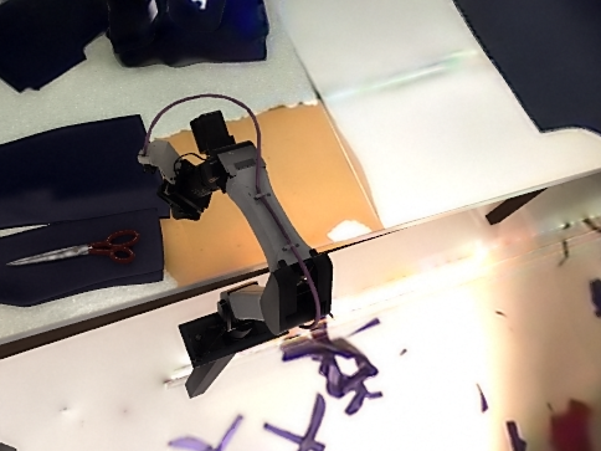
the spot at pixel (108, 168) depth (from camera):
4.1 ft
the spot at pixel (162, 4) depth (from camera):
4.8 ft
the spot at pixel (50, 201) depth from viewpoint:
3.9 ft
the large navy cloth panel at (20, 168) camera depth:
3.9 ft
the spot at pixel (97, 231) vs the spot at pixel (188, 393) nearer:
the spot at pixel (97, 231)
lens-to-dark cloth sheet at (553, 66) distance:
6.1 ft
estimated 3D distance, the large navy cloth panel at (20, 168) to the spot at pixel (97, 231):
0.8 ft
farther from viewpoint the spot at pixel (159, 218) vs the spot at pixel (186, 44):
the spot at pixel (186, 44)
